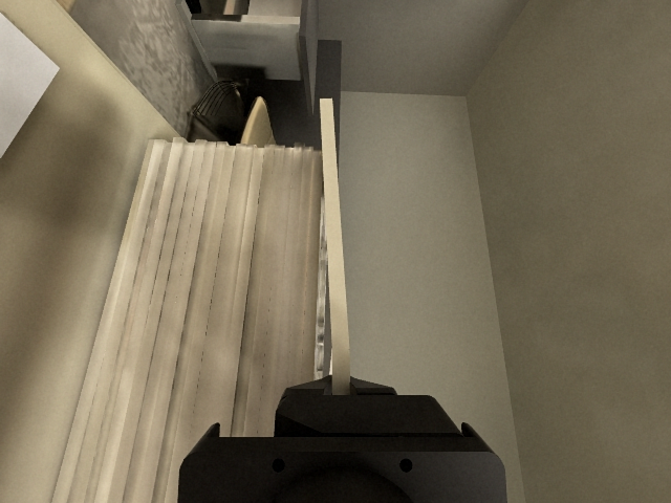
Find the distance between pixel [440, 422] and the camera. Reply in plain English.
The z-distance from the camera to pixel [440, 422] is 77 mm.

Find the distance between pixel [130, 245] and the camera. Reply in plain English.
The z-distance from the camera to pixel [130, 245] is 195 mm.

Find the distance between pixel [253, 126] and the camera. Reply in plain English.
The z-distance from the camera to pixel [253, 126] is 1232 mm.

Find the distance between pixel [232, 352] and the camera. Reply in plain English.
The z-distance from the camera to pixel [232, 352] is 177 mm.

